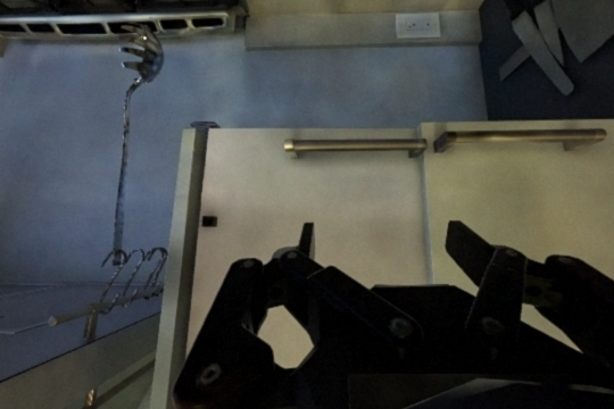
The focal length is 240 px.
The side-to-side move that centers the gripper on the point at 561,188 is 10 inches to the right.
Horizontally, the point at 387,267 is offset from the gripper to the right.
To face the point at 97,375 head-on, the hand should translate 11 inches to the left and 8 inches down.
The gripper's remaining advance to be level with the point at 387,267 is 4 inches.
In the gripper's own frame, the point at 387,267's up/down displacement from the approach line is 4 inches down.
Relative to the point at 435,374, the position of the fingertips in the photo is higher.
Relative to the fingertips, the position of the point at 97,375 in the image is lower.
